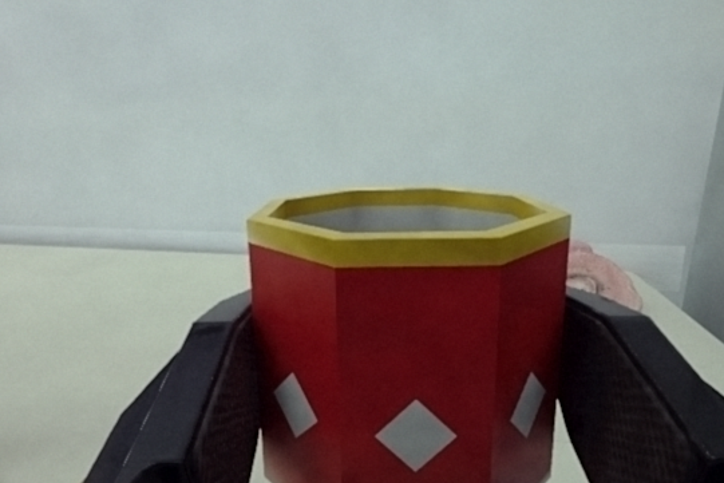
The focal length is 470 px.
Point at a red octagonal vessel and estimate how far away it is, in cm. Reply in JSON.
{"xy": [360, 316], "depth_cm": 6.6}
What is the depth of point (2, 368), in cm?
42.1
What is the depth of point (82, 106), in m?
0.774
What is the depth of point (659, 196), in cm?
64.6
